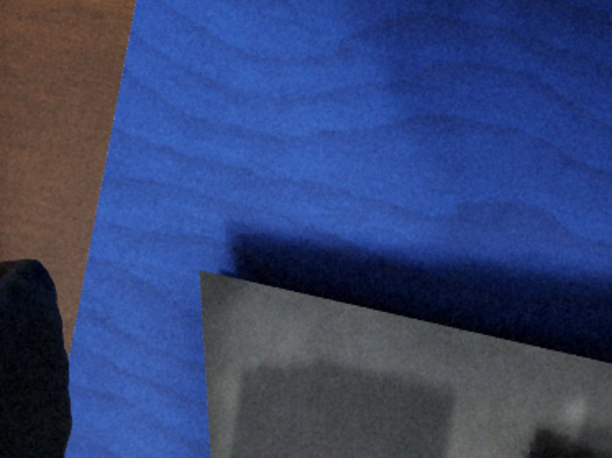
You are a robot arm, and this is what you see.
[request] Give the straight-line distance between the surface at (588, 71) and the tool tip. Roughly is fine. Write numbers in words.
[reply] Five centimetres.
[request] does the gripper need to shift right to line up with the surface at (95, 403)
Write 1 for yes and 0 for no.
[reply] 0
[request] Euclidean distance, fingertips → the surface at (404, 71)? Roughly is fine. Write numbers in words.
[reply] Five centimetres.
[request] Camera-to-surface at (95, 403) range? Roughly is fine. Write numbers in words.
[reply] Fifteen centimetres.
